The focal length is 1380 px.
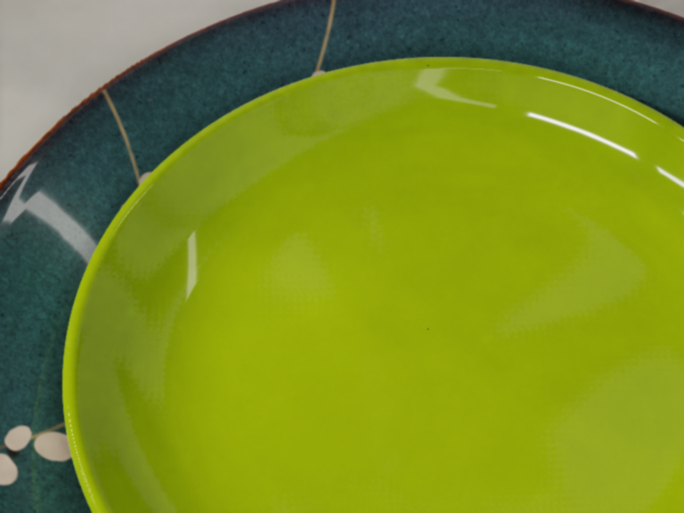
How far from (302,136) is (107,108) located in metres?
0.045

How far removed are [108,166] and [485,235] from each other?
86 mm

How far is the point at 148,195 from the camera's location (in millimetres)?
297

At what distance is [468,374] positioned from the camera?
0.933ft

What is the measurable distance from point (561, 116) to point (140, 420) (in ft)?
0.384

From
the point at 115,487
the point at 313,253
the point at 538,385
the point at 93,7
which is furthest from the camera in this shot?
the point at 93,7

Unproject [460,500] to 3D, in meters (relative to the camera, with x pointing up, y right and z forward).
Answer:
(-0.047, 0.023, 0.268)

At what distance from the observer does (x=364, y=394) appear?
11.13 inches

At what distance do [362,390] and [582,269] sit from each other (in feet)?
0.184

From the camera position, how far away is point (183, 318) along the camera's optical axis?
29.3 cm

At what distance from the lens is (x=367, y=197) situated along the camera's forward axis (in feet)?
1.024

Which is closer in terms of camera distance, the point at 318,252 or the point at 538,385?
the point at 538,385

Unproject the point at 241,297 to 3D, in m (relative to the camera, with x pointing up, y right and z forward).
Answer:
(-0.009, -0.022, 0.298)

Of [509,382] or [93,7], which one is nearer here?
[509,382]

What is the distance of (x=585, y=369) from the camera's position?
0.933 ft

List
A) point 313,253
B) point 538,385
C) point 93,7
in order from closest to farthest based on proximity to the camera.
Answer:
point 538,385 < point 313,253 < point 93,7

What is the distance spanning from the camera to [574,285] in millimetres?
297

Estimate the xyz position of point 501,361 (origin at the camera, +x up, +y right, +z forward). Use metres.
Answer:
(-0.022, 0.033, 0.286)

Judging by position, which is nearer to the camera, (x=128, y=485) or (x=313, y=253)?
(x=128, y=485)

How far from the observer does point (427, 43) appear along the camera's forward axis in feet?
1.083

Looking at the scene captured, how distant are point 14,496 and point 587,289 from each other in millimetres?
126

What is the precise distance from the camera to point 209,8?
0.377 meters

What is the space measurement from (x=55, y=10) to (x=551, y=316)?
0.563ft
